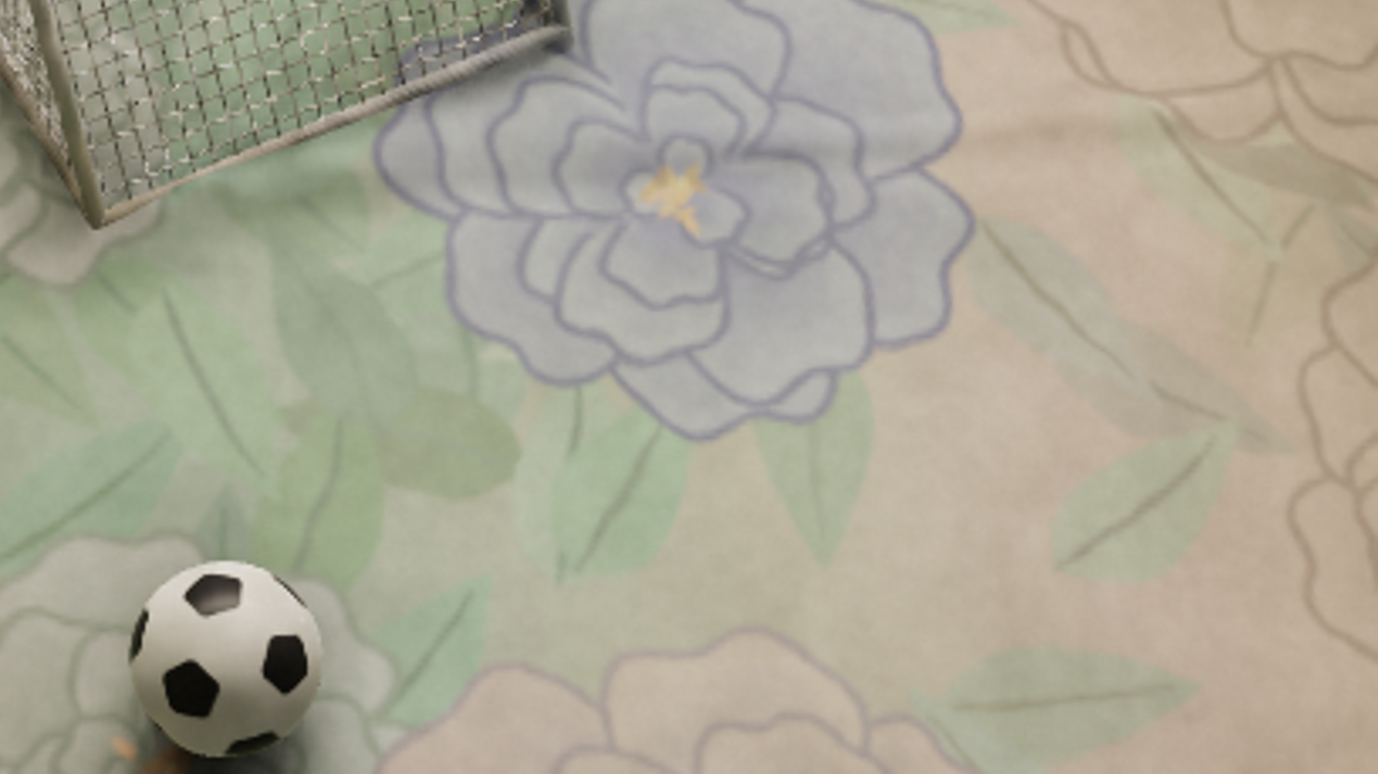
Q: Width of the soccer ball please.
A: 1.4 inches
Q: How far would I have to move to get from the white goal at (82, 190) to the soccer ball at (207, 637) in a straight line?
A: 4.5 inches
